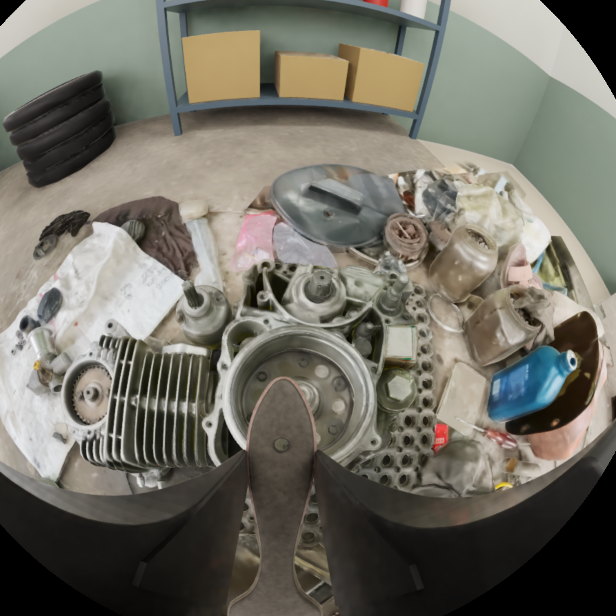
the grey engine block at x=296, y=319 fingertip range: 0.160 m.
